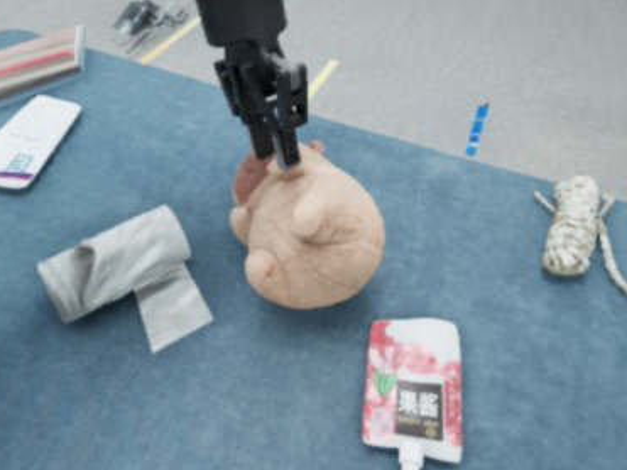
Query: depth check: pixel (242, 218) vs the tan animal toy @ (303, 232), which is farther
Result: pixel (242, 218)
Query: depth check: the red white spouted pouch @ (411, 362) vs pixel (256, 34), which is farther
Result: the red white spouted pouch @ (411, 362)
Query: depth check: pixel (142, 120) vs pixel (355, 426), which is farther
Result: pixel (142, 120)
Query: depth check: pixel (92, 442) vs pixel (149, 227), which is farther
Result: pixel (149, 227)
Query: How far does the camera sit from pixel (205, 217)?
Result: 23.9 in
Query: Tell me the distance between the tan animal toy @ (303, 232) and pixel (256, 34).
Result: 6.7 in
Query: How far is pixel (355, 426) away from the red white spouted pouch @ (411, 362)?
Result: 3.0 in
